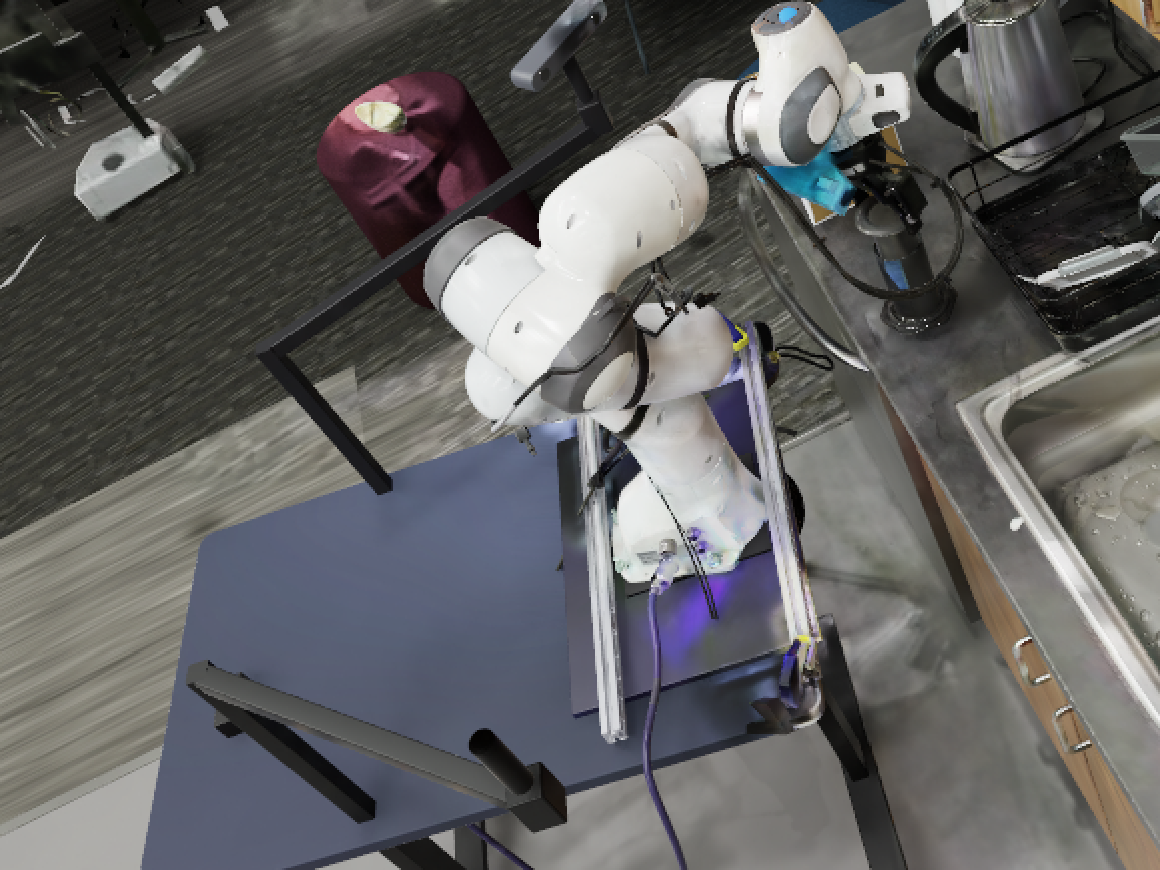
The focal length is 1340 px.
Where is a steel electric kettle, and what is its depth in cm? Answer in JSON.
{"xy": [1004, 107], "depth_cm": 187.4}
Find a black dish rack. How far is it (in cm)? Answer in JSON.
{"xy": [1050, 221], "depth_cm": 176.6}
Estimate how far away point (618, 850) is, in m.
2.396
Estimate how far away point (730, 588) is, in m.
1.713
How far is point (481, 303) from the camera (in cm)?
121.3
